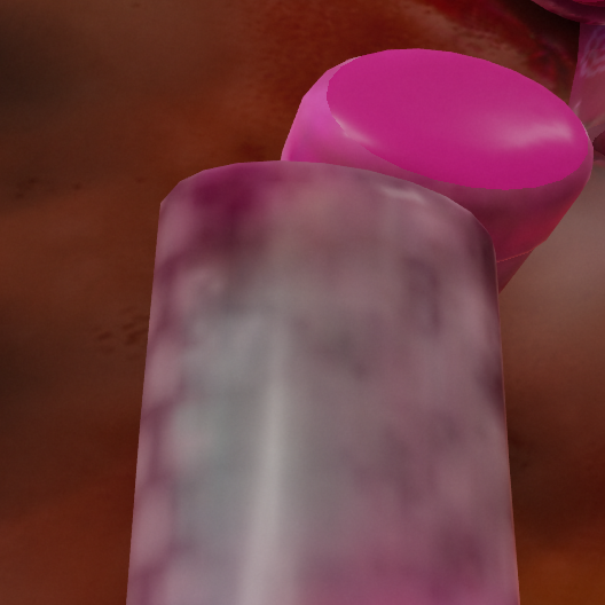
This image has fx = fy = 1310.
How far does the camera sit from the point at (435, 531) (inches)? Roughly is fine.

4 in

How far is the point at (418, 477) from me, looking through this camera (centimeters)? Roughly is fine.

11 cm

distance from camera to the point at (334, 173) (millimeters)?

125 mm

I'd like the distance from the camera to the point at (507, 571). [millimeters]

115 mm

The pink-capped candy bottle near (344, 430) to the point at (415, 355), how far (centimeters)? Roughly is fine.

1 cm

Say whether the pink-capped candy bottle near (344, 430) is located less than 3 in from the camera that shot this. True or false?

false

